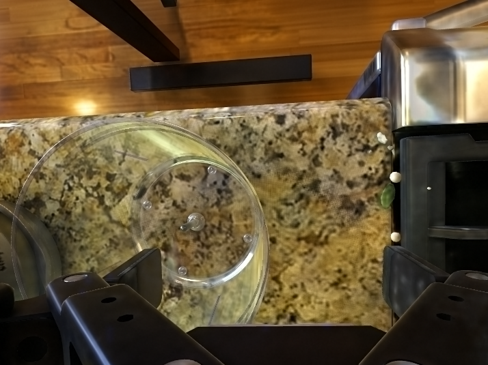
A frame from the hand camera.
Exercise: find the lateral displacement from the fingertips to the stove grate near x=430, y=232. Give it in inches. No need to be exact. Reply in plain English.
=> The lateral offset of the stove grate near x=430, y=232 from the gripper fingertips is 5 in to the right.
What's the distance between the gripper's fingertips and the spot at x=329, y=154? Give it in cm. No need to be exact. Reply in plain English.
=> The gap between the jaw tips and the spot at x=329, y=154 is about 13 cm.
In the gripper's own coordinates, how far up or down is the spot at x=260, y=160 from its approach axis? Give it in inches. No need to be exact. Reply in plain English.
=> The TCP, moving up or down in gripper coordinates to center on the spot at x=260, y=160, needs to go 2 in up.
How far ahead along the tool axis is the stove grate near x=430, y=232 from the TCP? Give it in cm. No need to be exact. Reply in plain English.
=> The forward distance from the fingertips along the approach axis to the stove grate near x=430, y=232 is 9 cm.
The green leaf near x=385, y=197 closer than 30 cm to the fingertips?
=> yep
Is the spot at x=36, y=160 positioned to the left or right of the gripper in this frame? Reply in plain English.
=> The spot at x=36, y=160 is positioned to the gripper's left.
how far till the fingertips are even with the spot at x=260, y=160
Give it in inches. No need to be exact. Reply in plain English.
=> In the gripper's forward direction, the gap from the tips to the spot at x=260, y=160 measures 5 in.
